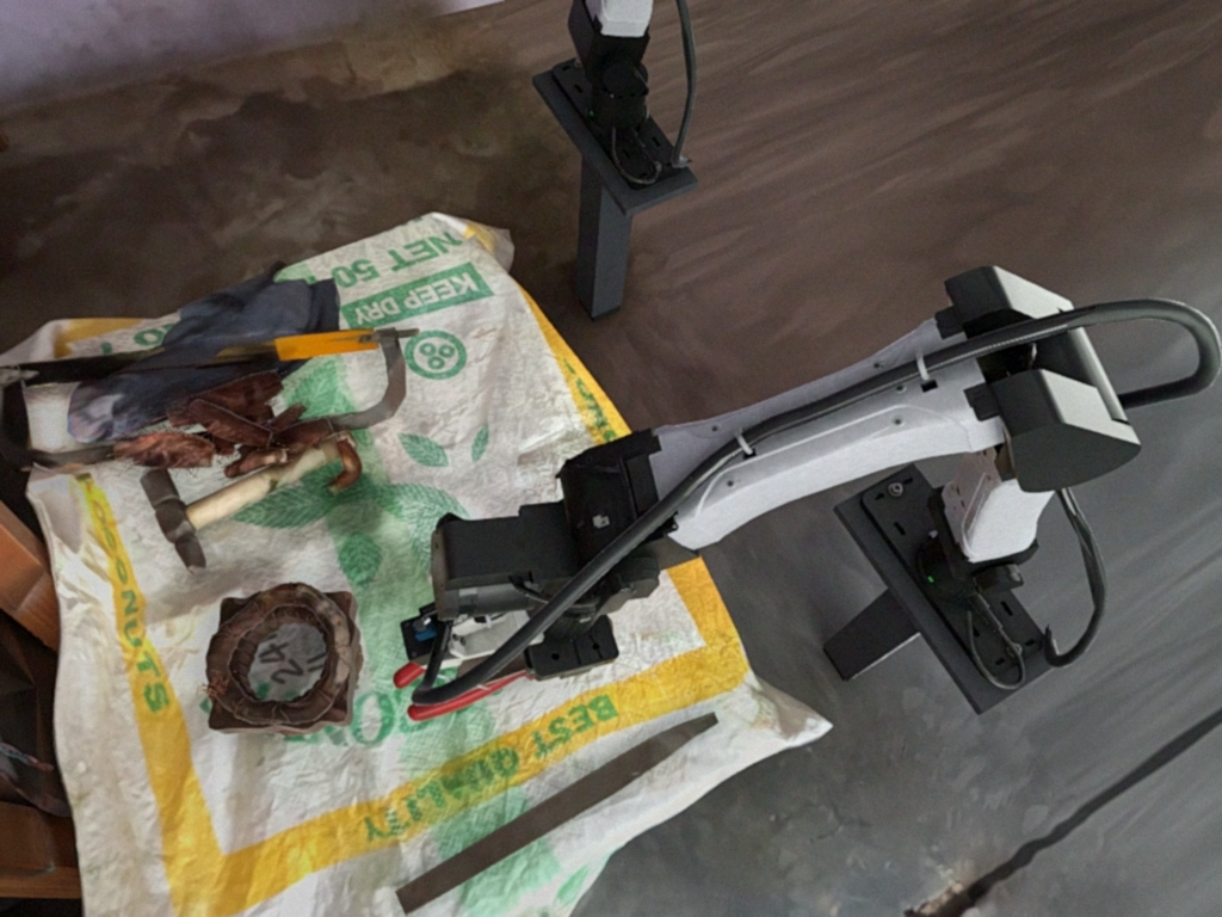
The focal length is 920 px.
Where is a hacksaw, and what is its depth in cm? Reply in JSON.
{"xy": [12, 429], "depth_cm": 87.1}
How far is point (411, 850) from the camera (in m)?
0.740
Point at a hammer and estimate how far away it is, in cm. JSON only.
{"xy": [174, 510], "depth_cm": 82.9}
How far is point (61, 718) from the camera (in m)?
0.713
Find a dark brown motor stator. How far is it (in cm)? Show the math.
Position in the image: (341, 637)
Edges: (205, 654), (362, 663)
Apparent span = sqrt((362 - 205)^2 + (663 - 654)^2) = 157 px
True span: about 12.4 cm
Depth = focal length * true span / apparent span = 920 * 12.4 / 157 = 72.7 cm
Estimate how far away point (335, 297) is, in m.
0.962
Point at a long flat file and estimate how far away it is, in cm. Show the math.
Position in the image: (493, 847)
Edges: (401, 904), (716, 715)
Apparent span = sqrt((716 - 401)^2 + (904 - 715)^2) = 367 px
True span: about 29.0 cm
Depth = focal length * true span / apparent span = 920 * 29.0 / 367 = 72.7 cm
